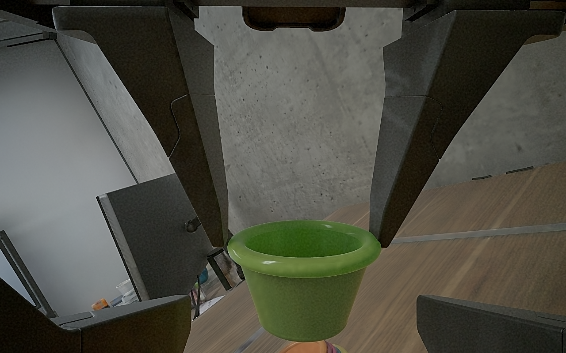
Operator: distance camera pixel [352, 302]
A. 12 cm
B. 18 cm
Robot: A
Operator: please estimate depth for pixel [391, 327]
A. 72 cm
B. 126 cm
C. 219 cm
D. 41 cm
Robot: D
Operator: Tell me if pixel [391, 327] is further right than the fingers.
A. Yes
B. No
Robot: A
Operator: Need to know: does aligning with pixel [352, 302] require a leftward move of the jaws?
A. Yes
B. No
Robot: B
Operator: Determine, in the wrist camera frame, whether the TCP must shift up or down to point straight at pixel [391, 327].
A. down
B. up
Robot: A
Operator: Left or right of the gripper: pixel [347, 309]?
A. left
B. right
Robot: B
